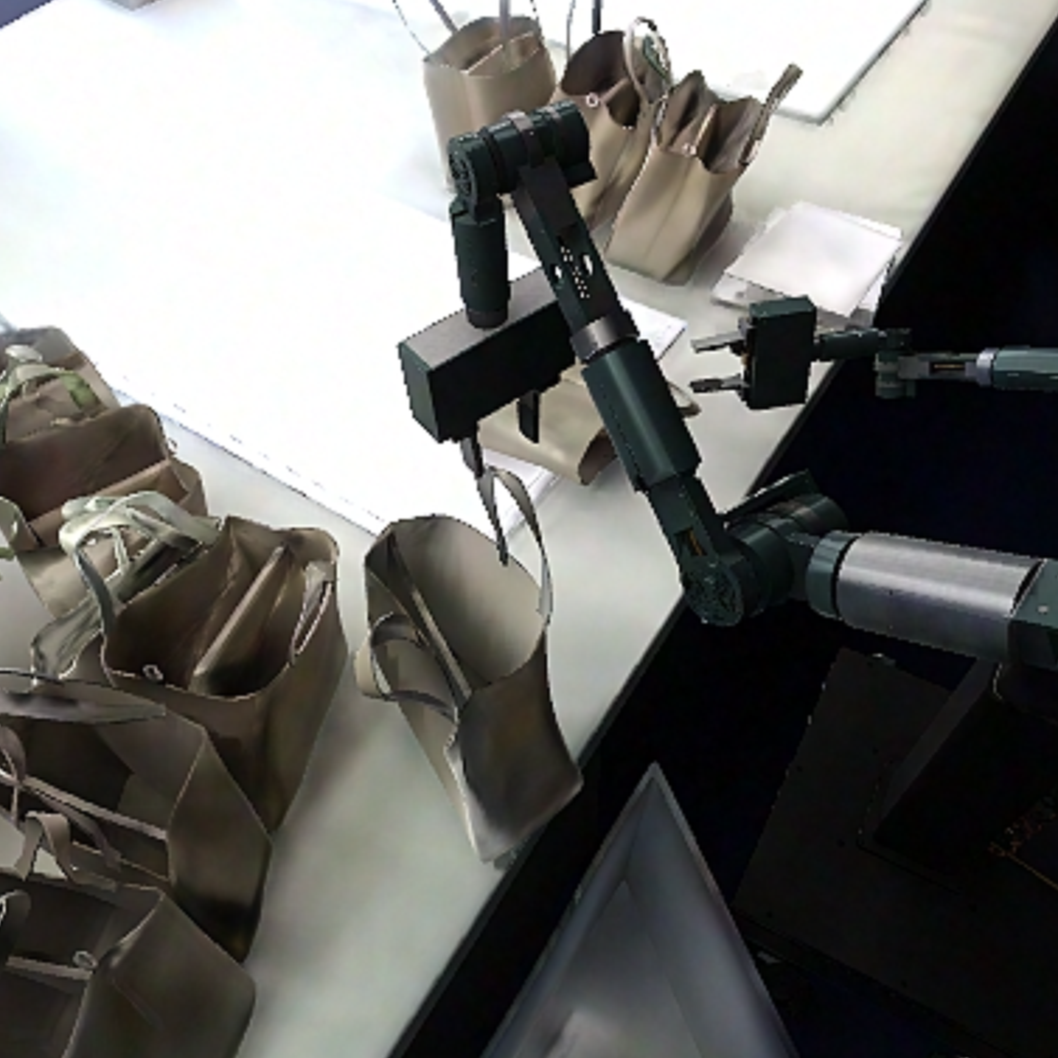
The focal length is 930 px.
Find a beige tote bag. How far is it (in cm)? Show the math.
Pixel: (498, 756)
Opposite edges: (435, 514), (490, 861)
Size in the image = sqrt((490 - 435)^2 + (861 - 514)^2) = 351 px
Real size: about 39.5 cm
Distance from the camera = focal length * real size / size in the image = 930 * 39.5 / 351 = 104.7 cm
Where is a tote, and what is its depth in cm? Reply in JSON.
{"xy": [82, 1039], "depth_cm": 75.1}
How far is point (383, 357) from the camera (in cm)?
152.8
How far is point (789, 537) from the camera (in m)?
0.665
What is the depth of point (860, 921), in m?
1.479
